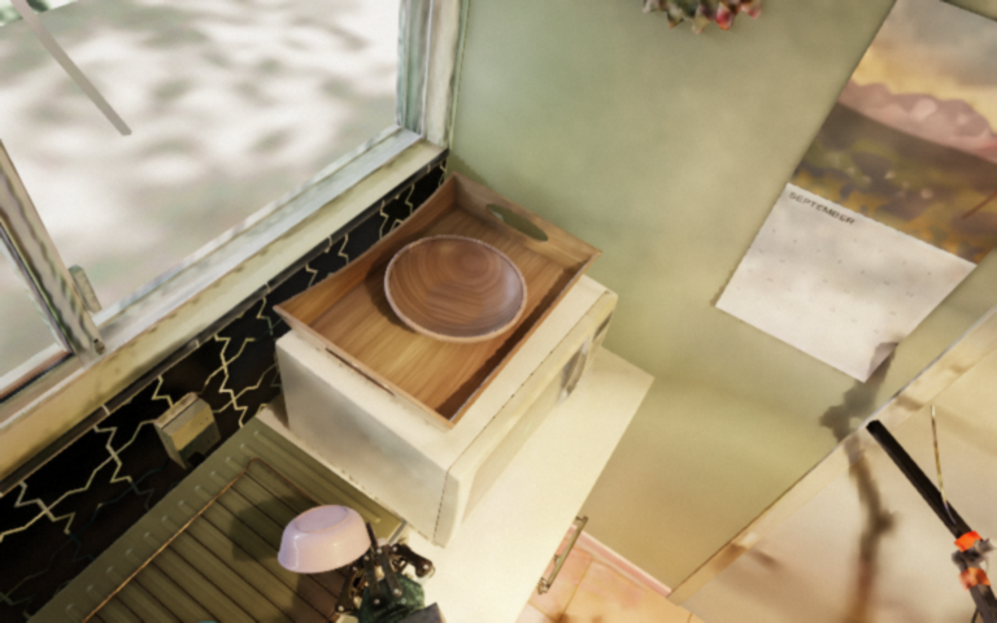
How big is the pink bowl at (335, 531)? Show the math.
Real size ~ 10.9 cm
Opposite edges: (278, 553), (364, 524)
Size in pixels = sqrt((364 - 278)**2 + (553 - 524)**2) = 91 px
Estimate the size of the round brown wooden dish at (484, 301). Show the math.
Real size ~ 25.2 cm
Opposite edges: (384, 288), (526, 288)
Size in pixels = 526 - 384 = 142 px
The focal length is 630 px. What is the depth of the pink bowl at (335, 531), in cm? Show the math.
Distance from the camera = focal length * real size / size in pixels = 630 * 10.9 / 91 = 75.5 cm
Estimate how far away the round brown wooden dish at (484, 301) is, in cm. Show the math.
Distance from the camera = focal length * real size / size in pixels = 630 * 25.2 / 142 = 111.8 cm
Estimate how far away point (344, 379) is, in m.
1.03
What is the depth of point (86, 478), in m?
0.95
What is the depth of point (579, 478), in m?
1.32
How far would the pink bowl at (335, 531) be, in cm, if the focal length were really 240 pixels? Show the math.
Distance from the camera = focal length * real size / size in pixels = 240 * 10.9 / 91 = 28.7 cm
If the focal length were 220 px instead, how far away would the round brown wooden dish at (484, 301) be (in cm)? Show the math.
Distance from the camera = focal length * real size / size in pixels = 220 * 25.2 / 142 = 39.0 cm
